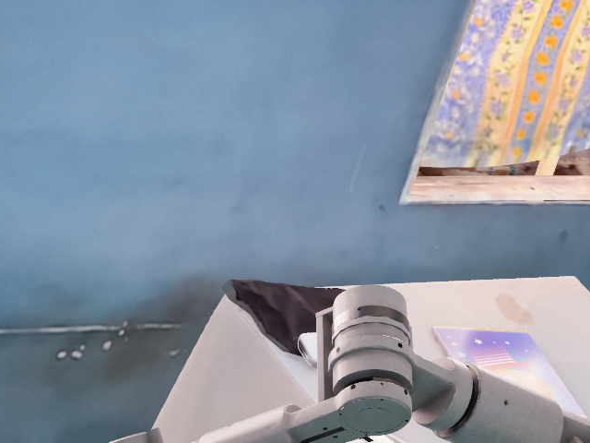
In terms of distance to the camera, which is greater: the surface at (533, 386) or the surface at (346, 338)?
=> surface at (533, 386)
In terms of distance to the camera, which is greater: the surface at (466, 417) or the surface at (564, 377)?
=> surface at (564, 377)
How far into the scene is the surface at (447, 372), counting from the camera in metres? Digits only.
=> 2.60
depth of the surface at (384, 411)
Measure in metres. Digits only.
=> 2.52
